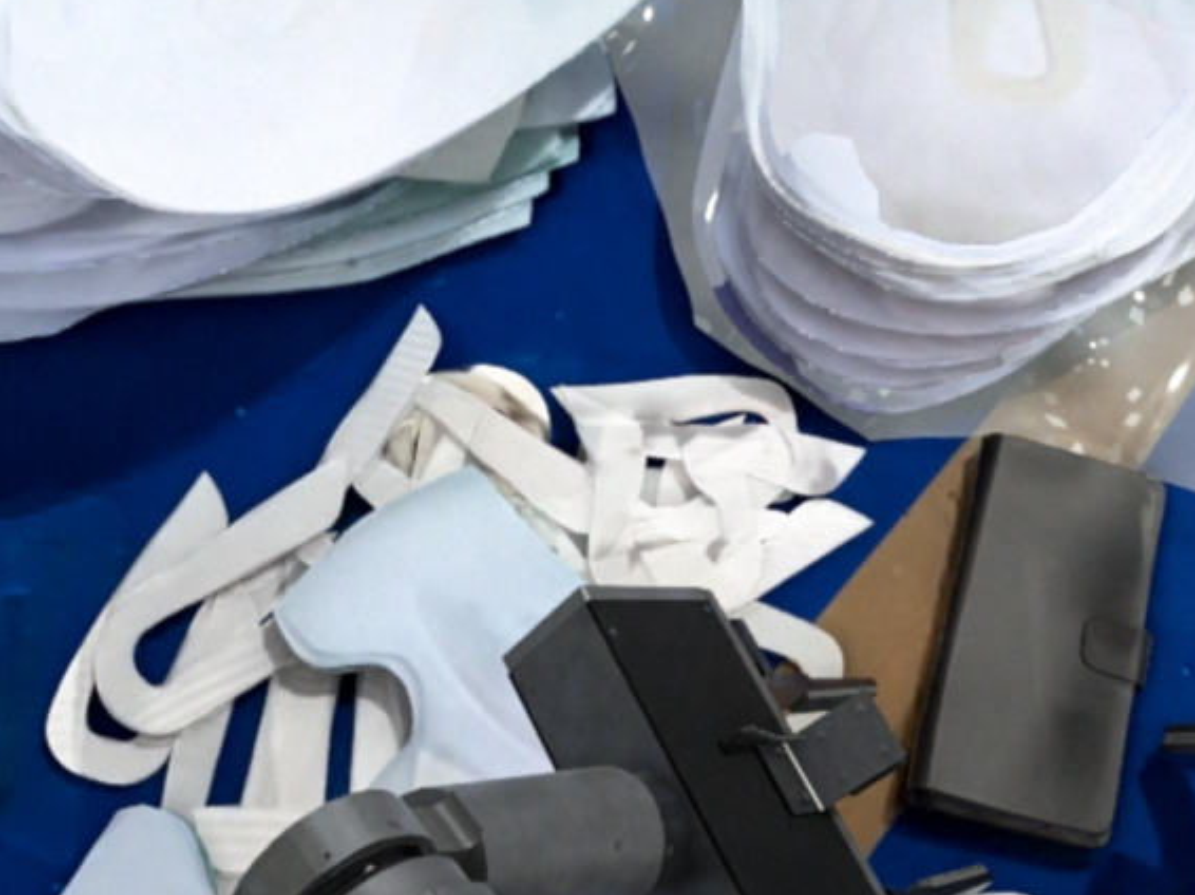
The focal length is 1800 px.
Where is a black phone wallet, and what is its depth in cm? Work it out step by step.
Location: (1067, 608)
Opposite edges: (1003, 831), (1086, 456)
Apparent size = √((1086 - 1003)² + (831 - 456)²) = 384 px
True size ≈ 16.8 cm
Distance from the camera = focal length × true size / apparent size = 1800 × 16.8 / 384 = 78.8 cm
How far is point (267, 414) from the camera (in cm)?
83.3
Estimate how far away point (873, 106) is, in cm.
81.7
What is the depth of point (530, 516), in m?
0.794
